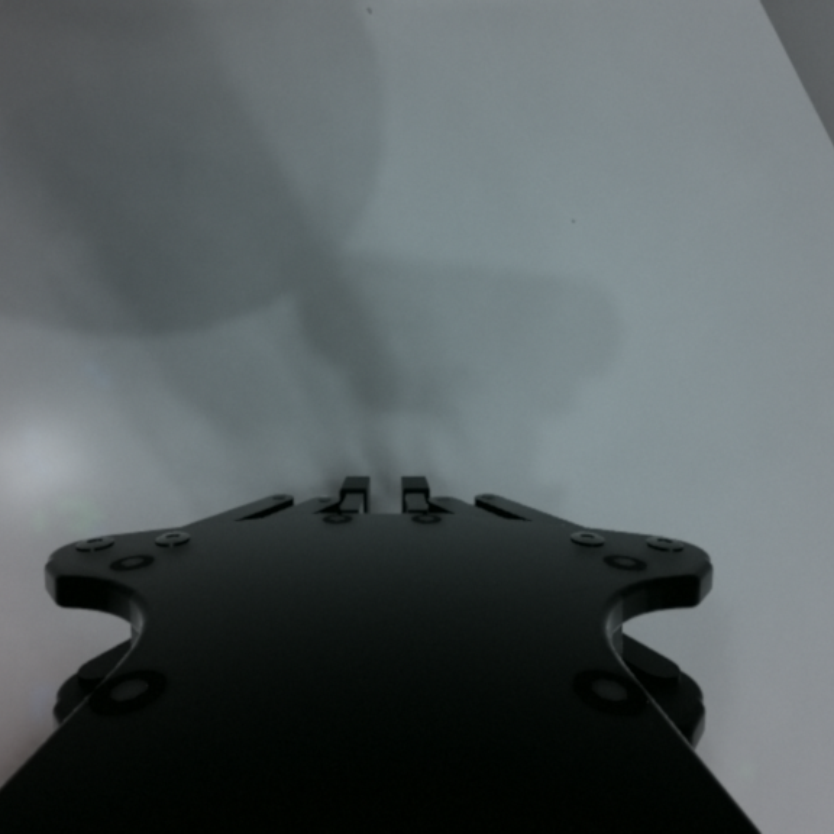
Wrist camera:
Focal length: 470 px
- In a straight line, how far is point (x=178, y=296) from the fingertips, in inches?
= 3.4
- Along the approach axis, how far is point (x=81, y=181) ahead of the jaws, in inches?
= 0.3
- Is the separation between point (x=744, y=284) and the tool tip below 5in? Return a boolean.
= false
- What two moves in the plane at right angles to the fingers would put the TCP in line with point (x=81, y=181), in inches? Count right and down as positive.
= [-3.4, -3.6]
